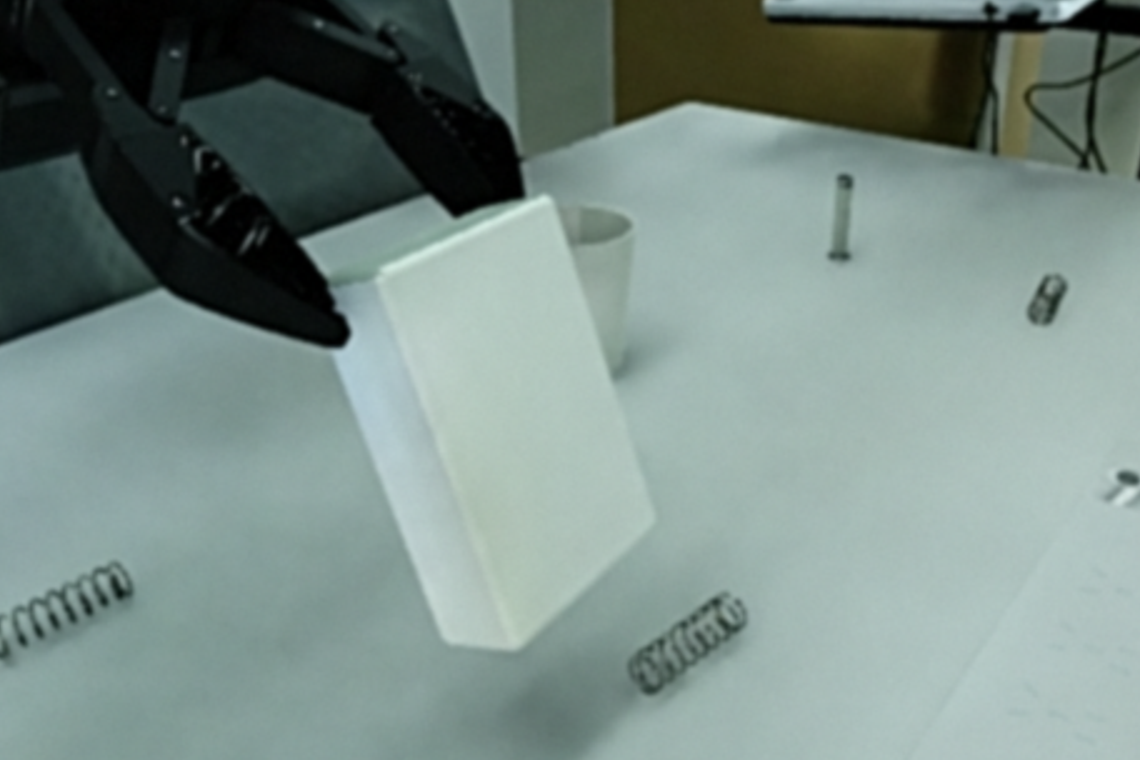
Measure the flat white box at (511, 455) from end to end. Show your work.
Actual size ≈ 12.5 cm
Opposite edges: (425, 232), (569, 606)
Size in pixels = sqrt((569 - 425)^2 + (606 - 232)^2) = 401 px
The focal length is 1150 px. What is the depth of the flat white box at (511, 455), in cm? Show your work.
Distance from the camera = focal length * actual size / size in pixels = 1150 * 12.5 / 401 = 35.8 cm
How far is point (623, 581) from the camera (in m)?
0.470
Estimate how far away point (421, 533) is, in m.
0.348
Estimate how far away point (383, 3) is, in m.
0.908
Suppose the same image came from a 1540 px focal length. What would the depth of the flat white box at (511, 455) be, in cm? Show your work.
Distance from the camera = focal length * actual size / size in pixels = 1540 * 12.5 / 401 = 48.0 cm
